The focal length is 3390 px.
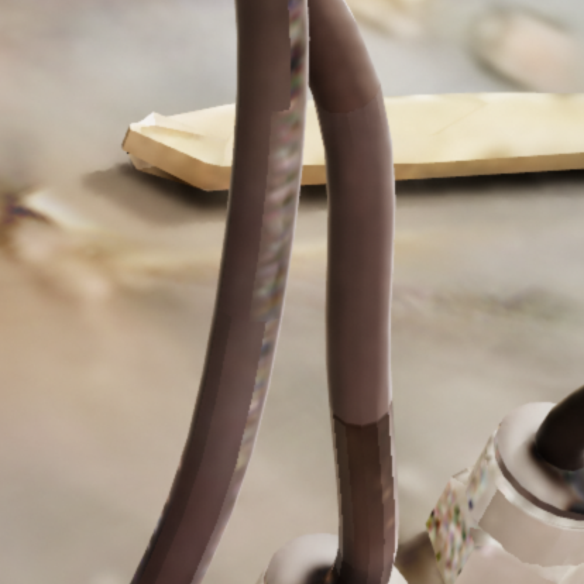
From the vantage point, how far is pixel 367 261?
322 millimetres

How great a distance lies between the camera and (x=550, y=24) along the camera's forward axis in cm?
49.6

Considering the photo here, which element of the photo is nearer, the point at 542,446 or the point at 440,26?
the point at 542,446

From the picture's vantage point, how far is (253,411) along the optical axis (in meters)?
0.32

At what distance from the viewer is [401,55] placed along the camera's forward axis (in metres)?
0.48

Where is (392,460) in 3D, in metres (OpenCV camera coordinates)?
(0.010, 0.017, 0.349)

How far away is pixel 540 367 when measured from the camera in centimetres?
44.2

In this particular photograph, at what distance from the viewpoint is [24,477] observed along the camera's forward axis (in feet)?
1.30

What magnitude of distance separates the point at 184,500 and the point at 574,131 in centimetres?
15.8

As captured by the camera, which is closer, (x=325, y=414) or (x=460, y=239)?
(x=325, y=414)

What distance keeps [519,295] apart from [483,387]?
2.0 cm

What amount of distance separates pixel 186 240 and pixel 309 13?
13.8 centimetres

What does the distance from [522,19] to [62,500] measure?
0.13 meters

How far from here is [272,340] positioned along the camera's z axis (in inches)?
12.31

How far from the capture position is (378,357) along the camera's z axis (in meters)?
0.33

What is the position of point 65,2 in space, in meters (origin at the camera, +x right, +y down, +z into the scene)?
(-0.031, -0.039, 0.461)

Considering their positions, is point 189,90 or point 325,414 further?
point 189,90
